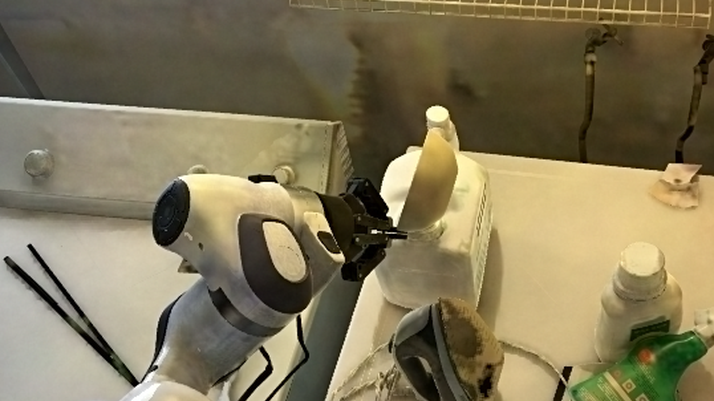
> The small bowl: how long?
0.12m
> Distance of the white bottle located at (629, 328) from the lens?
1.31m
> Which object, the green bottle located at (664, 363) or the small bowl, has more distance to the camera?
the green bottle
